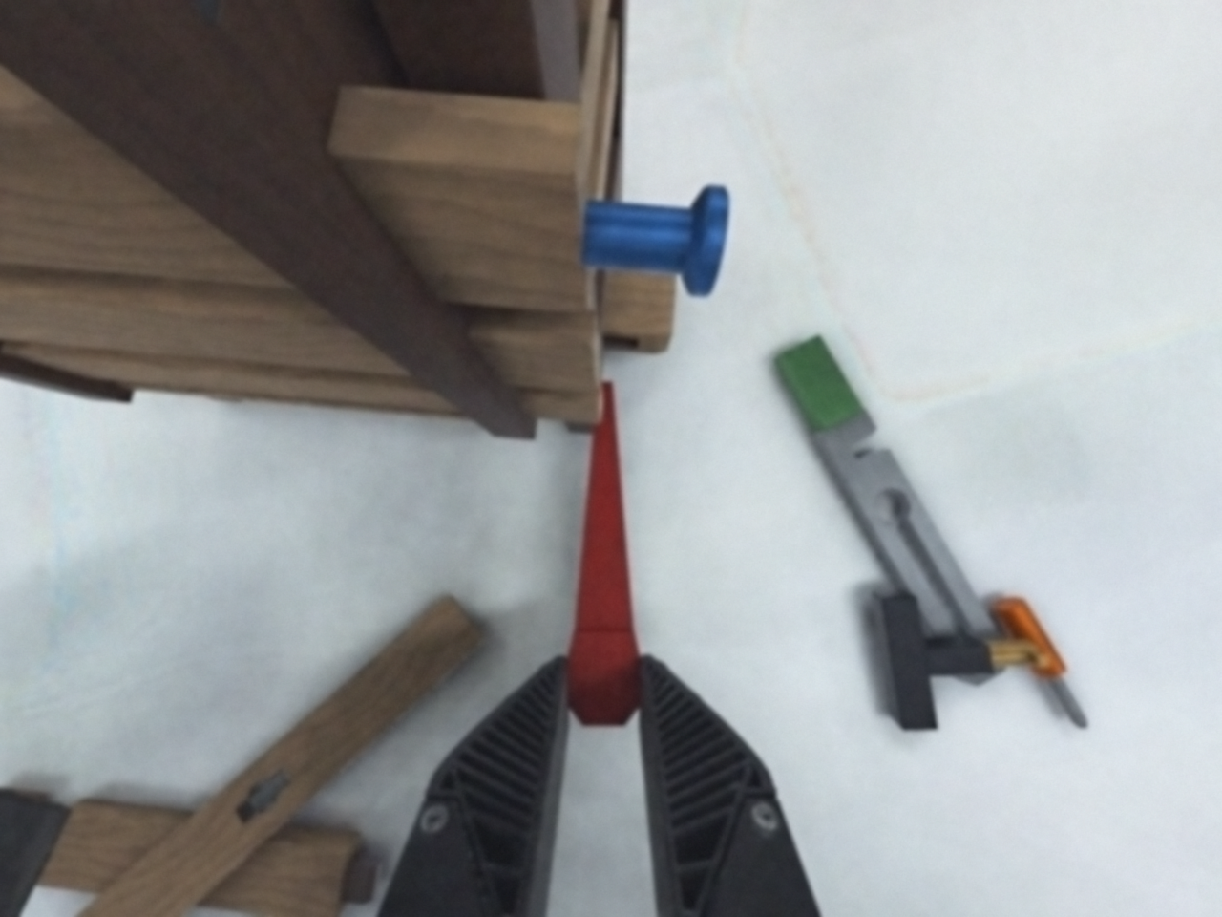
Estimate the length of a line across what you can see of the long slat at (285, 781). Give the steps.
Real span ≈ 2.2 cm
Edge pixels: (262, 754), (305, 804)
Span in pixels = √((305 - 262)² + (804 - 754)²) = 66 px
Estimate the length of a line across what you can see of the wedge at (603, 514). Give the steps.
Real span ≈ 10.3 cm
Edge pixels: (603, 381), (603, 726)
Span in pixels = 726 - 381 = 345 px
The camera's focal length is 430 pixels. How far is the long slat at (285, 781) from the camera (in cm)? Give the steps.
Depth = focal length · real span / span in pixels = 430 · 2.2 / 66 = 14.3 cm
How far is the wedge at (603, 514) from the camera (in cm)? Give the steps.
Depth = focal length · real span / span in pixels = 430 · 10.3 / 345 = 12.8 cm
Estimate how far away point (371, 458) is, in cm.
17.4
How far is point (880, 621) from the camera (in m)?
0.155
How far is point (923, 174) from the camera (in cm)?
19.4
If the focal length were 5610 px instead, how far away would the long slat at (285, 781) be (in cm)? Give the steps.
Depth = focal length · real span / span in pixels = 5610 · 2.2 / 66 = 187.0 cm
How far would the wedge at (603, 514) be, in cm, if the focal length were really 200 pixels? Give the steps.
Depth = focal length · real span / span in pixels = 200 · 10.3 / 345 = 6.0 cm
